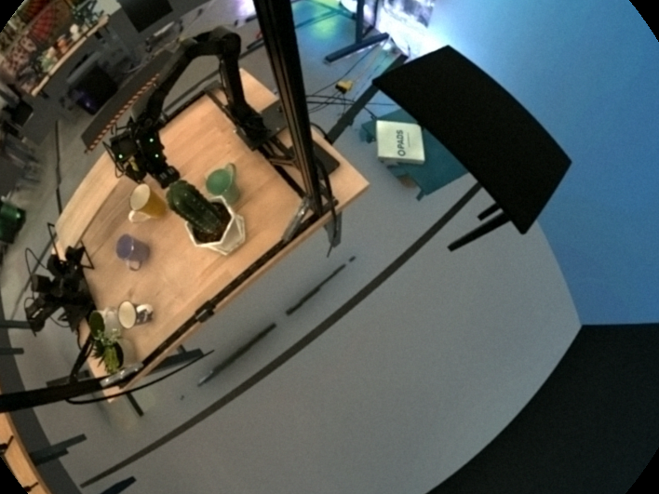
[INFO] point x=520, y=230 depth from viewpoint: 70.3 centimetres
[INFO] estimated depth of the cactus at x=206, y=217: 57.9 centimetres
[INFO] estimated depth of the green succulent plant at x=123, y=352: 62.5 centimetres
[INFO] measured depth of the purple coffee mug at x=126, y=251: 71.5 centimetres
[INFO] the carton at x=389, y=145 or point x=143, y=301 nearer camera: point x=143, y=301
[INFO] point x=450, y=65 depth from viewpoint: 84.3 centimetres
